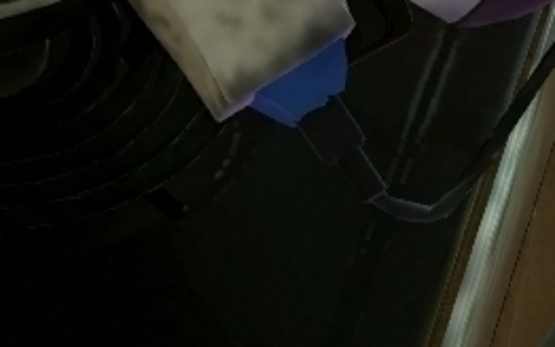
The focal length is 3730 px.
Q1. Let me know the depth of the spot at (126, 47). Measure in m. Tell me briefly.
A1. It's roughly 1.085m from the lens.

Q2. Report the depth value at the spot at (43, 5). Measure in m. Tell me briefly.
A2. Approximately 1.080m.

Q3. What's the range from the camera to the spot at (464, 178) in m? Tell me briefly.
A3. Its depth is about 0.946m.

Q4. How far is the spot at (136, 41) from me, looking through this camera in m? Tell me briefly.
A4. The camera is 1.079m from the spot at (136, 41).

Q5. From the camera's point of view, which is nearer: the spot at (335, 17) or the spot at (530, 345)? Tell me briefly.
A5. The spot at (335, 17), it seems.

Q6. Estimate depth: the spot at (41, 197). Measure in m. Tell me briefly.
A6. 1.081m.

